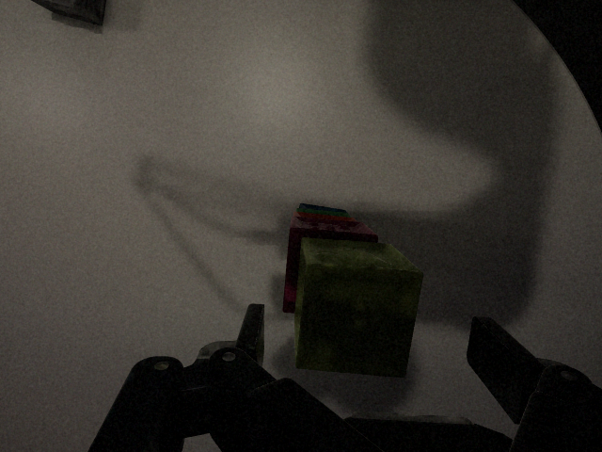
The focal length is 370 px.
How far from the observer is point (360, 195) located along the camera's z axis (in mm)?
431

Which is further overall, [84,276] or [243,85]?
[84,276]

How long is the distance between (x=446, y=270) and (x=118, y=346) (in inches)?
16.68

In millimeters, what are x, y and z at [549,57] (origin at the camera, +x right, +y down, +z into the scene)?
(265, -180, 404)

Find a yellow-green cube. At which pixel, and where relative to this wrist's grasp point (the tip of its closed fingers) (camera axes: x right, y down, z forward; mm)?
(373, 286), offset (7, -12, 4)

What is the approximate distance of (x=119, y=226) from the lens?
1.427ft

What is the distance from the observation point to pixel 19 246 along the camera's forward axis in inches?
17.26

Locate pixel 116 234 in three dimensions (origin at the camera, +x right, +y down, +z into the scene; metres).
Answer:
(-0.225, 0.011, 0.437)

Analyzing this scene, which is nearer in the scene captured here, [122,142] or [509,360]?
[509,360]

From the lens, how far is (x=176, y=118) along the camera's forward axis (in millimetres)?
410

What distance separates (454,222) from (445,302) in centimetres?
10.0

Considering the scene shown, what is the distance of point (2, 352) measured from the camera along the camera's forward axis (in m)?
0.467

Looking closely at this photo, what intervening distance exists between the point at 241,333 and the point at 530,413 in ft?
0.274

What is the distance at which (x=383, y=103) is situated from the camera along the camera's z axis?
0.411 metres

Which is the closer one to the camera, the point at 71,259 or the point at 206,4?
the point at 206,4

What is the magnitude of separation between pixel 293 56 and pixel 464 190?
245 millimetres

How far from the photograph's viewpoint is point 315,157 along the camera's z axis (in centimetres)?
42.2

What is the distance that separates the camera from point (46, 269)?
0.445m
